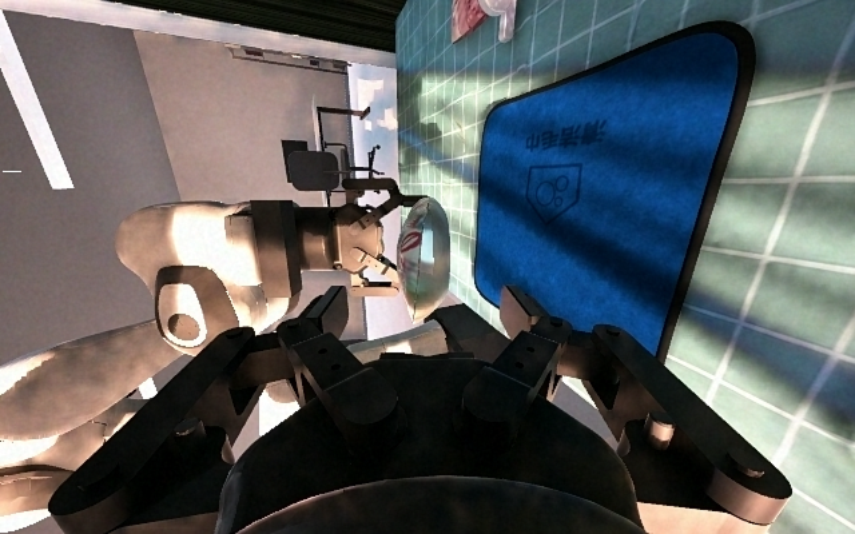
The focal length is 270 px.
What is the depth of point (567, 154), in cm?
28.4
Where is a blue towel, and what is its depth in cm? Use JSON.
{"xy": [588, 198], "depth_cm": 26.8}
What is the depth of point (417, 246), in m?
0.18
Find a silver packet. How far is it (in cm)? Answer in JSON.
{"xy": [426, 235], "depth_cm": 17.4}
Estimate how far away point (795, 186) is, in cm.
15.6
